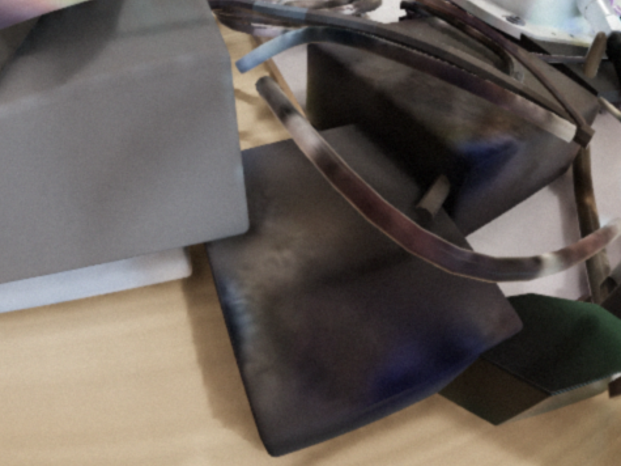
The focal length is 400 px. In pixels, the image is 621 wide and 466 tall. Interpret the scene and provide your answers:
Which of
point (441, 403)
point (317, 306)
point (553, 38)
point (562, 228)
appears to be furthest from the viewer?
point (553, 38)

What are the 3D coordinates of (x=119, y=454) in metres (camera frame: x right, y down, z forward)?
(-0.065, 0.082, 0.117)

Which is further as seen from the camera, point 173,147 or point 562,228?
point 562,228

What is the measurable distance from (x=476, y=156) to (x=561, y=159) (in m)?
0.087

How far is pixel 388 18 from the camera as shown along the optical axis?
0.323 meters

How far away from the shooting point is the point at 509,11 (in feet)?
0.860

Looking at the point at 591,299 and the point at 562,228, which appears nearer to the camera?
the point at 591,299

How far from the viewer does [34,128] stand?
0.242ft

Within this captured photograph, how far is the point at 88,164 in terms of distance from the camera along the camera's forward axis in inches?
3.42

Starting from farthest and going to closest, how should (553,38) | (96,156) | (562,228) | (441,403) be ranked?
(553,38) → (562,228) → (441,403) → (96,156)

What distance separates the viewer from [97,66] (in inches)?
2.98

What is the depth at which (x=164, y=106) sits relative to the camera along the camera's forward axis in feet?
0.271

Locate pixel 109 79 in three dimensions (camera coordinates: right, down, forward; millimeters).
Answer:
(-43, -33, 73)

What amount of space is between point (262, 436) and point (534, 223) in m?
0.157

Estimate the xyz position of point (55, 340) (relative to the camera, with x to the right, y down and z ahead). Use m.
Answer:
(-0.106, 0.049, 0.142)

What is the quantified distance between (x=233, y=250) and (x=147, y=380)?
6.4 cm

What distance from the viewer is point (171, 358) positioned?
143mm

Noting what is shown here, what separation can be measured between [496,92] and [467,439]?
0.403ft

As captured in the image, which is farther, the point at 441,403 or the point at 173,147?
the point at 441,403

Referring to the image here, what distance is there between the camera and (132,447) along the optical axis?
0.394 feet

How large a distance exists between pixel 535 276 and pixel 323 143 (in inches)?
2.43

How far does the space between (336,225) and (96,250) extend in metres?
0.078

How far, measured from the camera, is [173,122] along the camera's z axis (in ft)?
0.285
